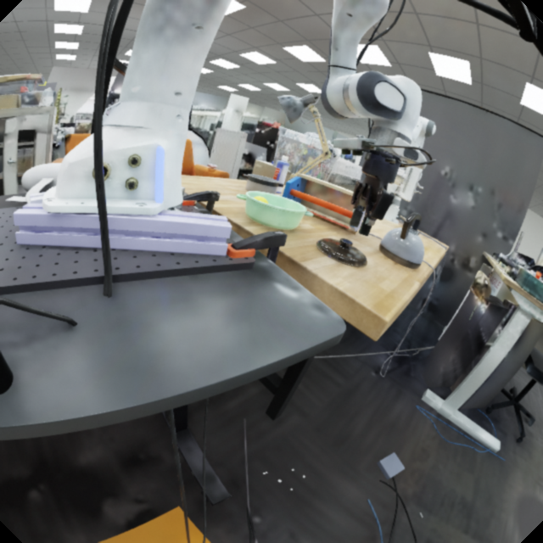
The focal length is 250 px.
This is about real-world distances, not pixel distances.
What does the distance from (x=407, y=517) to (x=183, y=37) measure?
4.741 feet

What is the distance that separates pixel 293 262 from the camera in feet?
1.484

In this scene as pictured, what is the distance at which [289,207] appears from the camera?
672mm

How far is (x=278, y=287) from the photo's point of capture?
33.4 cm

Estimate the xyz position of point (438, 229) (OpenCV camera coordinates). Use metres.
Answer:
(1.525, -0.384, 1.957)

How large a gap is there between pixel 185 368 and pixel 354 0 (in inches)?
23.83

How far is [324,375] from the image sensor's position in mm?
1223

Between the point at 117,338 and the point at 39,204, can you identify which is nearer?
the point at 117,338

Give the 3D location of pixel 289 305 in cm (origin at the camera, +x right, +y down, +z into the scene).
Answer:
(2.2, 4.0, 30.2)

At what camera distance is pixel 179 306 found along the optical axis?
24.4 cm

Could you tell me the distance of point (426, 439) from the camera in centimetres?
92.0

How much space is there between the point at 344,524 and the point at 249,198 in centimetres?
109.4

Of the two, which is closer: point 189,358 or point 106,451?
point 189,358

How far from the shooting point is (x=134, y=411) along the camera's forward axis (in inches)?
5.44

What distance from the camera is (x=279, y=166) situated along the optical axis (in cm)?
99.6

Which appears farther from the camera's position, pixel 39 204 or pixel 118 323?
pixel 39 204

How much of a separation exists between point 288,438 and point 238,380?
2.899ft
